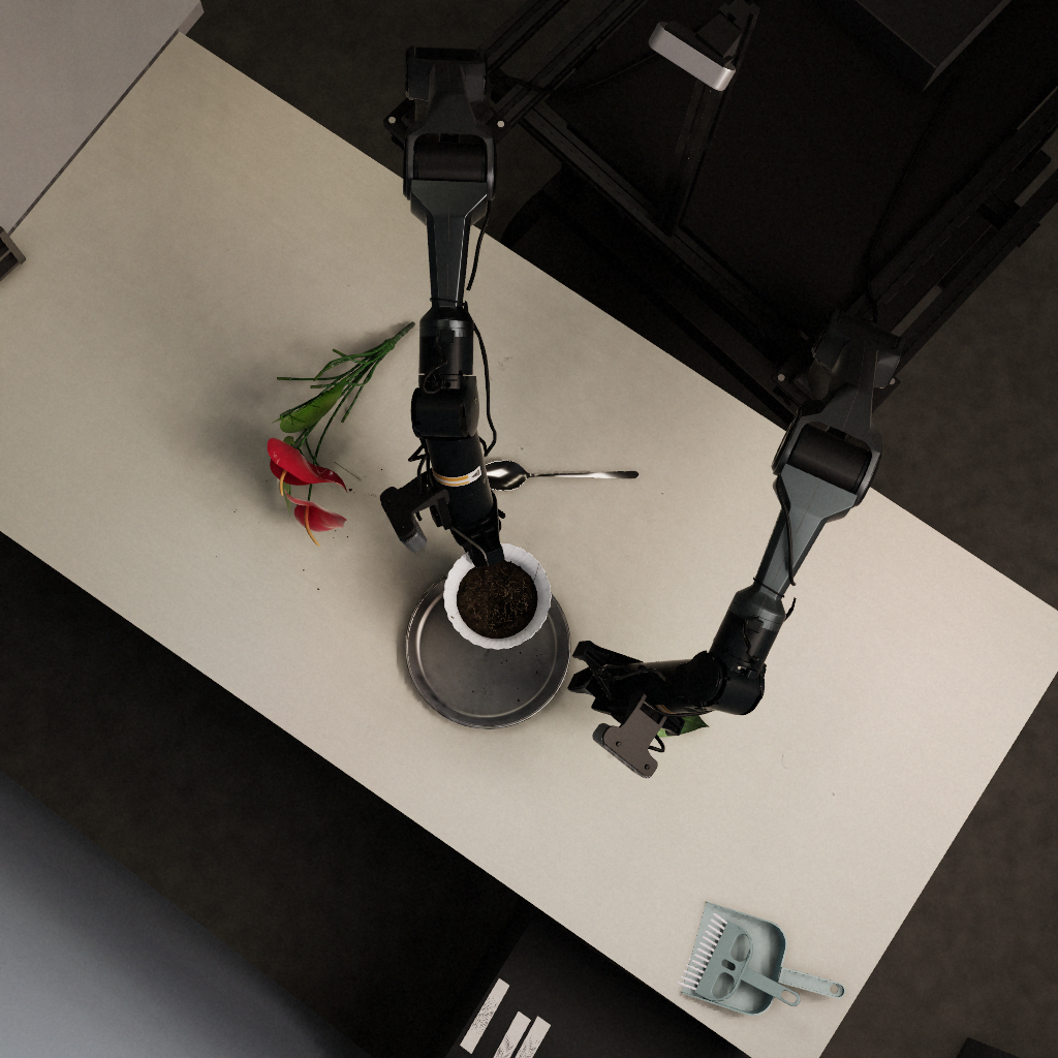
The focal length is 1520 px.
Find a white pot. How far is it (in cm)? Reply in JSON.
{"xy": [514, 553], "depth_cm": 176.7}
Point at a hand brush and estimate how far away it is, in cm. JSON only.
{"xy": [730, 934], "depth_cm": 178.7}
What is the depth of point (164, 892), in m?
2.507
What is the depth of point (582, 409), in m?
1.921
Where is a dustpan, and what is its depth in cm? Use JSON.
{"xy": [763, 938], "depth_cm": 179.7}
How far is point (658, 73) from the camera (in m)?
2.036
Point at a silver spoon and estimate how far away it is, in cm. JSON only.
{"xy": [503, 469], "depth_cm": 189.6}
